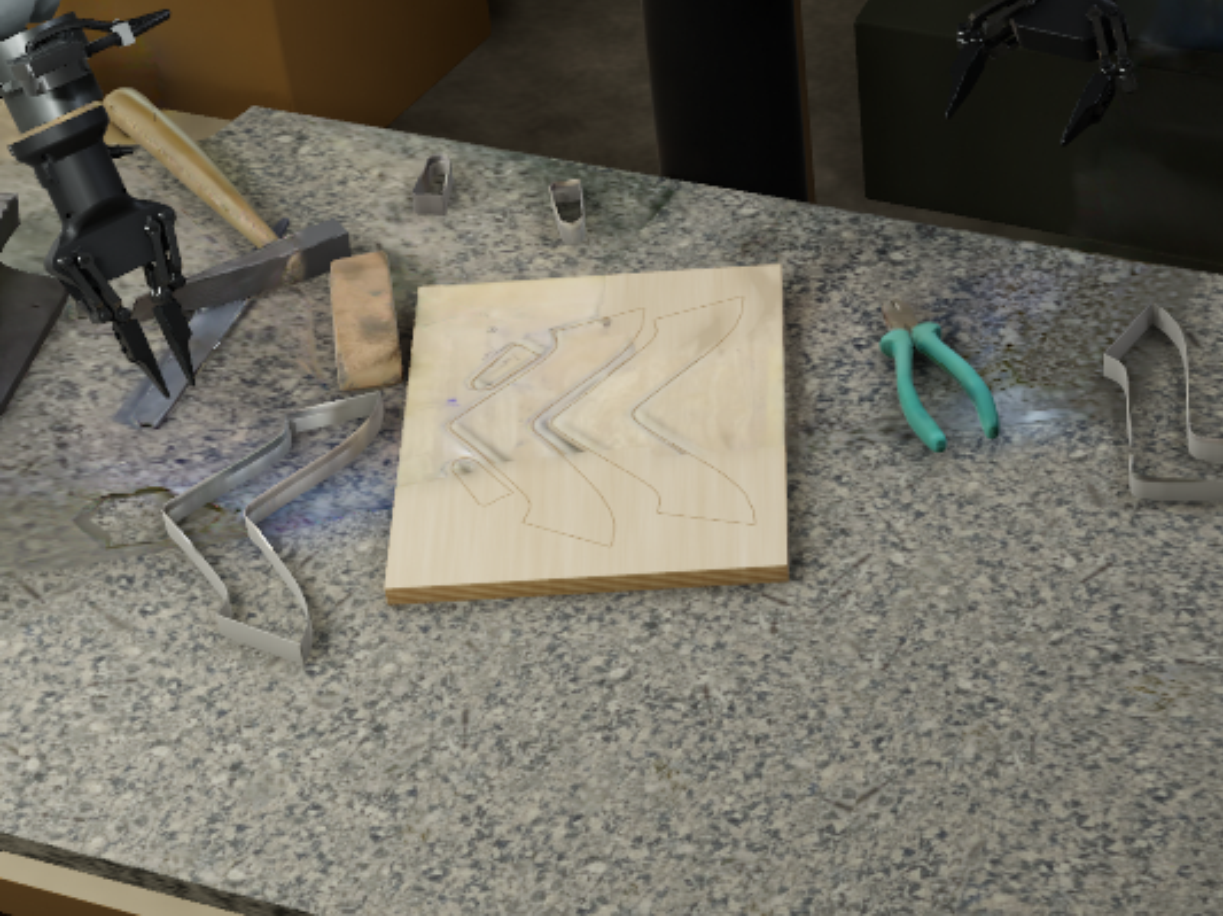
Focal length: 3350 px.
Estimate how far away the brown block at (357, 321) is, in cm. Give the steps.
True span ≈ 4.6 cm
Edge pixels: (332, 324), (396, 317)
Apparent span = √((396 - 332)² + (324 - 317)²) = 64 px
Distance = focal length · true span / apparent span = 3350 · 4.6 / 64 = 240.8 cm
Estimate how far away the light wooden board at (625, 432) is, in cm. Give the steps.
True span ≈ 26.7 cm
Edge pixels: (401, 445), (784, 423)
Apparent span = √((784 - 401)² + (445 - 423)²) = 384 px
Distance = focal length · true span / apparent span = 3350 · 26.7 / 384 = 232.9 cm
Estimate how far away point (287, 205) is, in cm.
259.2
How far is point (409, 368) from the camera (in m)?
2.40
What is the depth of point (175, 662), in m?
2.21
